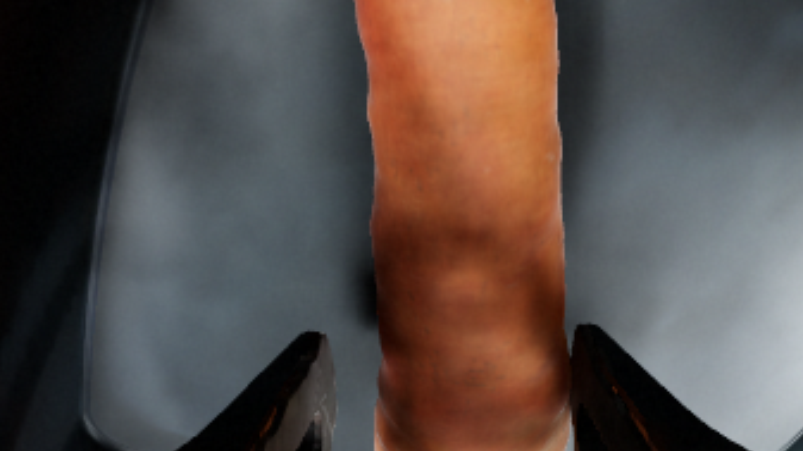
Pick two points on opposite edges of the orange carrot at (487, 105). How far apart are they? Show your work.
Physical size ≈ 2.3 cm
Edge pixels: (367, 112), (557, 102)
Size in the image = √((557 - 367)² + (112 - 102)²) = 190 px
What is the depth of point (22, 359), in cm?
6.8
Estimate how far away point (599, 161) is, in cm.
10.0
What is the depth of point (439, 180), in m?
0.07
